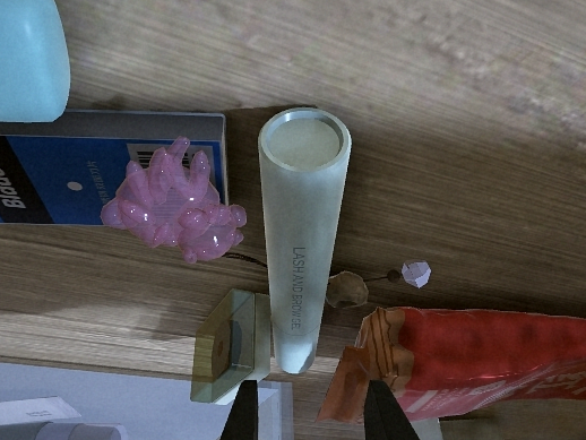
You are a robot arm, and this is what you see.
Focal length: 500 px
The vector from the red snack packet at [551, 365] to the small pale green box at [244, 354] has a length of 3.6 in.
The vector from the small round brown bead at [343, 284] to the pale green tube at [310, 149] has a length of 2.4 in.
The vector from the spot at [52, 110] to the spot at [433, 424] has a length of 9.4 in.
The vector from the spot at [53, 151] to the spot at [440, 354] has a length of 4.5 in.
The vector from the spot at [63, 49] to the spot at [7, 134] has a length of 0.9 in.
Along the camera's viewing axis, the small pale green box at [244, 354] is 5.5 in out.
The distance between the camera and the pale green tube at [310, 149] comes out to 3.5 in.
